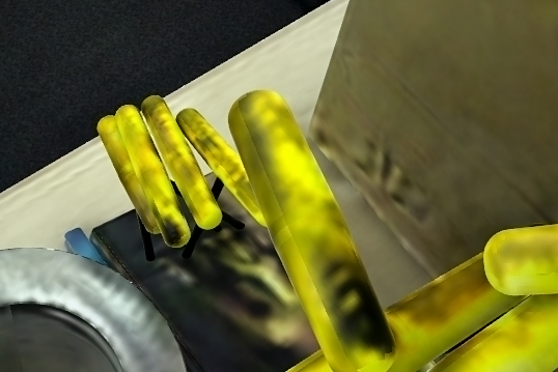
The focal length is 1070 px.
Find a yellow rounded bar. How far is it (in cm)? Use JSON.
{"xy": [538, 262], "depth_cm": 28.5}
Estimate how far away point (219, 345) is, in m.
0.44
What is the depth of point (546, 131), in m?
0.40
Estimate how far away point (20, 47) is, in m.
1.62
